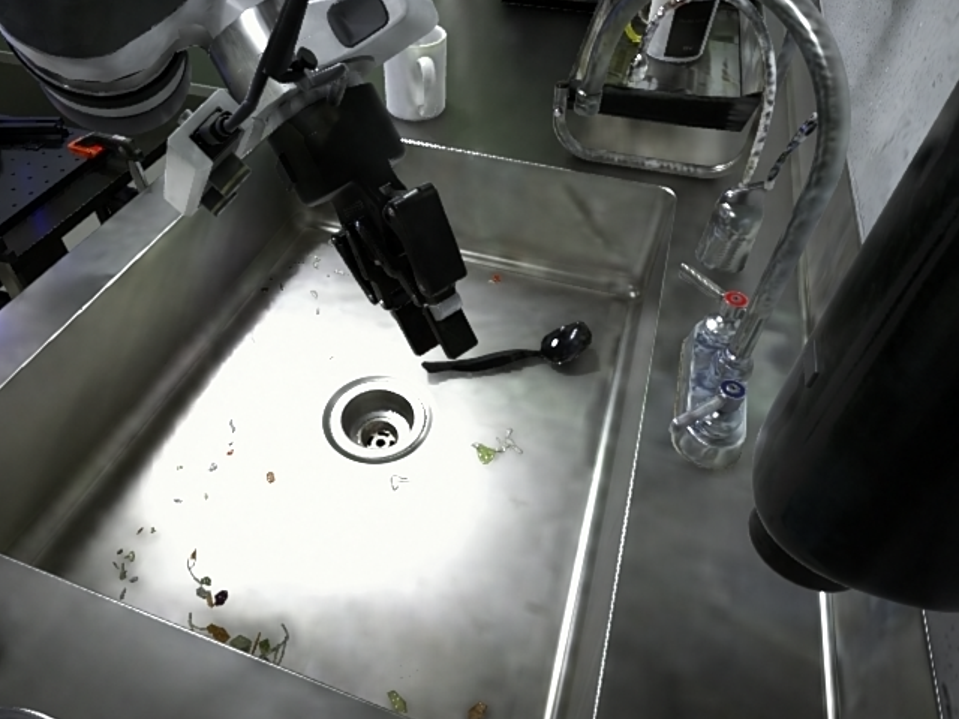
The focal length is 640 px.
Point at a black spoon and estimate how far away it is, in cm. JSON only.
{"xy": [561, 342], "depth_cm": 81.4}
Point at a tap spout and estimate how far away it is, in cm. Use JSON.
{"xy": [797, 229], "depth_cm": 41.8}
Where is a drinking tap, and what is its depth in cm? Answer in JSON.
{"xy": [739, 229], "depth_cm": 62.9}
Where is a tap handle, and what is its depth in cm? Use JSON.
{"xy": [728, 402], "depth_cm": 46.9}
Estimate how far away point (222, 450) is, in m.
0.72
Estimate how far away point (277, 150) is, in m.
0.38
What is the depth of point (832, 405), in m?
0.24
